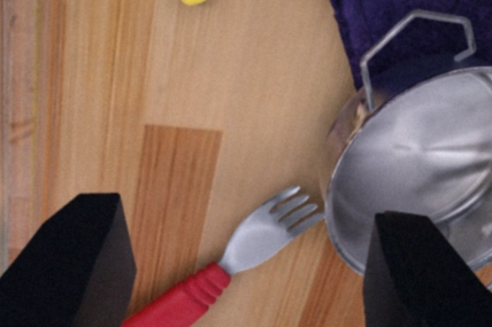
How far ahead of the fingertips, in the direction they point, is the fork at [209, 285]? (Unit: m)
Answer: 0.082
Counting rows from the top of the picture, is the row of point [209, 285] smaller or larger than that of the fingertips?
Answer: larger
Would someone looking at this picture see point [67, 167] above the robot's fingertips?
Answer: yes
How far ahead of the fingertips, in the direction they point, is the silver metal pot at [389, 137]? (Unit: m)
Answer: 0.112
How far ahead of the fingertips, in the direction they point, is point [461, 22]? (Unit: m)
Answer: 0.095
